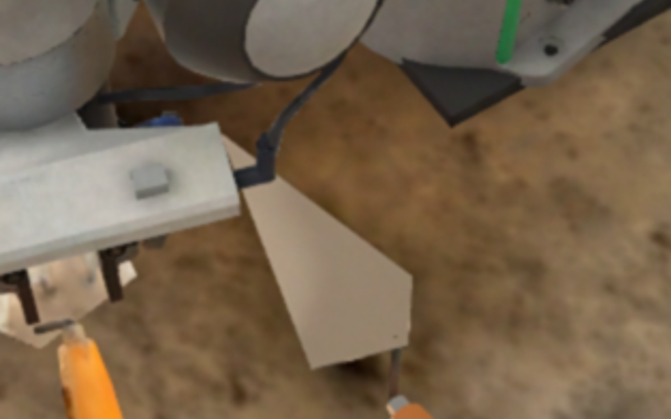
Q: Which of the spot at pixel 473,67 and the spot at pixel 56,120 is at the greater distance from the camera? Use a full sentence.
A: Checking the spot at pixel 473,67 against the spot at pixel 56,120, the farther from the camera turns out to be the spot at pixel 473,67.
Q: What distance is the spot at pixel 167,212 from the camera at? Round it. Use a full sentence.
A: The distance between the camera and the spot at pixel 167,212 comes out to 1.3m.
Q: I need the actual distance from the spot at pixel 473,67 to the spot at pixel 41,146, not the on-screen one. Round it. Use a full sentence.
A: The direct distance between the spot at pixel 473,67 and the spot at pixel 41,146 works out to 0.5m.
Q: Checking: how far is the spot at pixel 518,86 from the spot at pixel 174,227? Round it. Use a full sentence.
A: As the crow flies, the spot at pixel 518,86 to the spot at pixel 174,227 is 0.5m.
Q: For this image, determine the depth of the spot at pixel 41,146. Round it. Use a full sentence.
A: Measured from the camera, the spot at pixel 41,146 is 1.3m away.
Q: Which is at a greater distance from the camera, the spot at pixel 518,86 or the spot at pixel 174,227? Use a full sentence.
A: Of the spot at pixel 518,86 and the spot at pixel 174,227, the camera is farther from the spot at pixel 518,86.
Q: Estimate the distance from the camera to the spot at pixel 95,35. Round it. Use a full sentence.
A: The distance between the camera and the spot at pixel 95,35 comes out to 1.3m.
